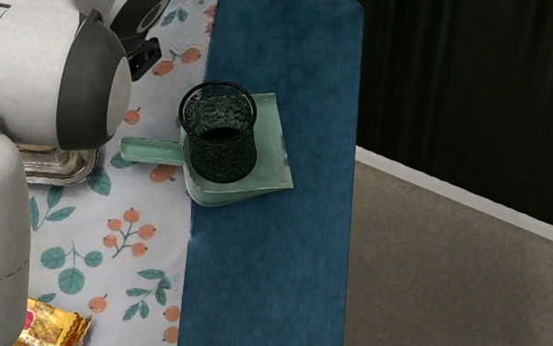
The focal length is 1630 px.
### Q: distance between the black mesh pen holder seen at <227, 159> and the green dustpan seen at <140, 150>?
0.11 meters

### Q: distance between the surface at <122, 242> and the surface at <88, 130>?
0.66 meters

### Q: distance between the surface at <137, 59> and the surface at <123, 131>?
0.12 meters

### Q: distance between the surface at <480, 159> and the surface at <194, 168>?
0.81 meters

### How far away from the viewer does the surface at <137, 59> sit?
1.97 meters

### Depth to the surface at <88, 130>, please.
1.32 meters

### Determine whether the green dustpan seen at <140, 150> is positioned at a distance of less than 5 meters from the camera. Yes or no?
yes

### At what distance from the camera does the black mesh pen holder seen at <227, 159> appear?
1.97 meters

